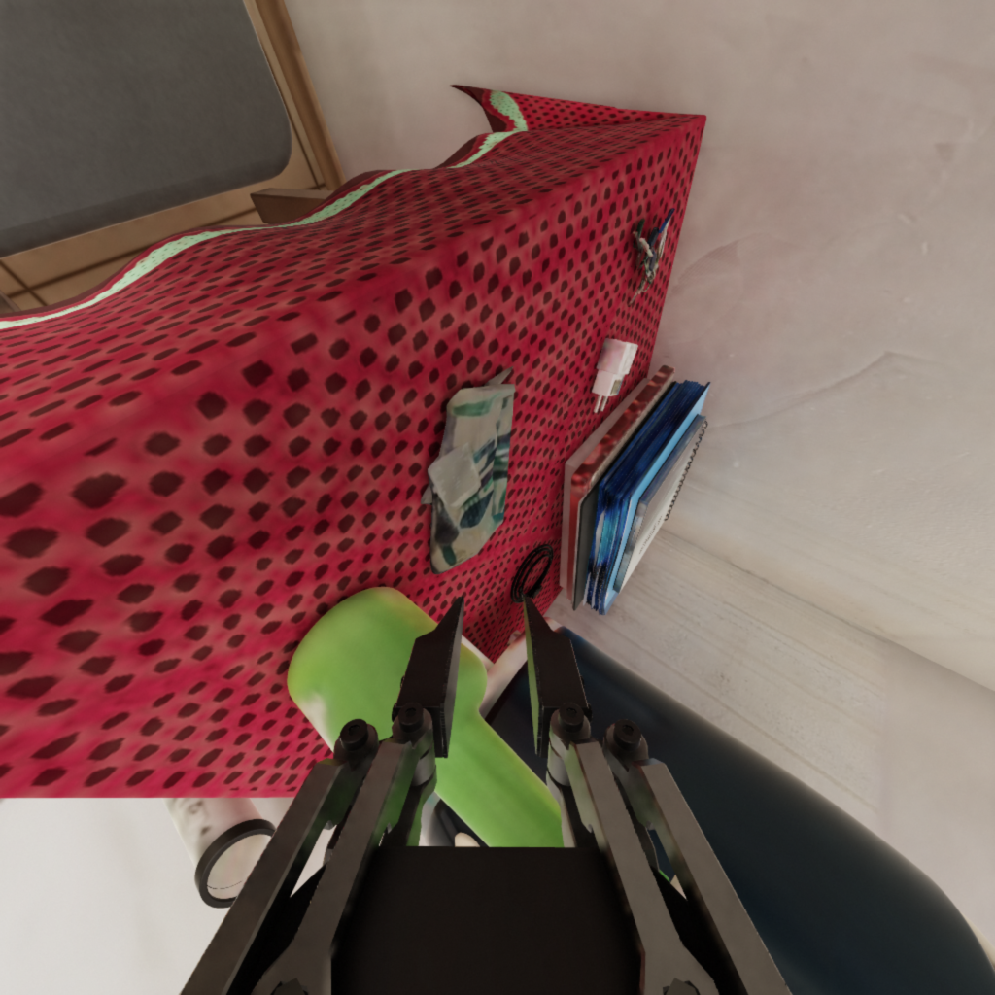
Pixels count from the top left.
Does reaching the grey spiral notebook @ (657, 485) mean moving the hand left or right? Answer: Right
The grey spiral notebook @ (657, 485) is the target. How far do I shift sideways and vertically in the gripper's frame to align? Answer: 18.0 centimeters right and 3.2 centimeters down
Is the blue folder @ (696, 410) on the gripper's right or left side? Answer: Right
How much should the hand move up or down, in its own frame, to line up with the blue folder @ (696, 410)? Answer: 3.9 centimeters up
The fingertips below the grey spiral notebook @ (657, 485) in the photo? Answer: Yes
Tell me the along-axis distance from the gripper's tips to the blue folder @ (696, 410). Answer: 33.2 centimeters
